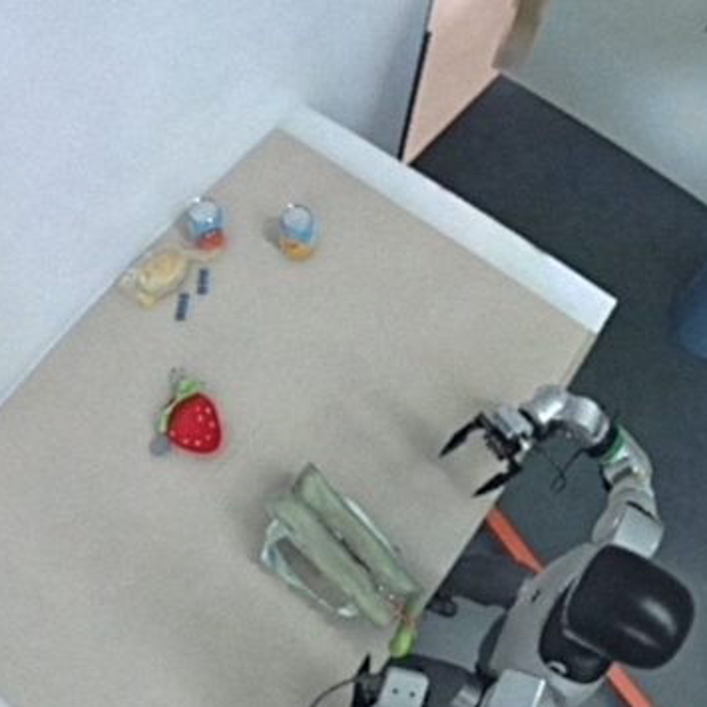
Q: Checking: how far is the point at <644, 263> from the yellow bread at pixel <152, 271>?
(A) 26.5 cm
(B) 94.2 cm
(C) 177.8 cm
(D) 49.9 cm
A: (C) 177.8 cm
Q: Checking: how far is the red strawberry plush keychain at pixel <194, 425> from the green pouch at pixel <305, 492>?
(A) 24.6 cm
(B) 5.2 cm
(C) 11.3 cm
A: (A) 24.6 cm
Q: Checking: how far is the point at <64, 650> from the point at <556, 626>?
(A) 46.5 cm
(B) 29.1 cm
(C) 18.1 cm
(D) 74.5 cm
A: (D) 74.5 cm
Q: Checking: how far is the point at <447, 552> from the point at <375, 379>?
(A) 45.1 cm
(B) 32.0 cm
(C) 63.5 cm
(D) 22.7 cm
A: (B) 32.0 cm
Q: Checking: how far is the point at <461, 140> from the point at <395, 494>?
(A) 524.7 cm
(B) 299.0 cm
(C) 170.3 cm
A: (C) 170.3 cm
Q: Estimate the distance from the camera to the yellow bread at pixel <152, 271>.
(A) 116.4 cm
(B) 169.6 cm
A: (A) 116.4 cm
Q: Could you estimate how far the point at <395, 494> is from the camera?
(A) 109.2 cm
(B) 233.6 cm
(C) 51.0 cm
(D) 23.8 cm
A: (A) 109.2 cm
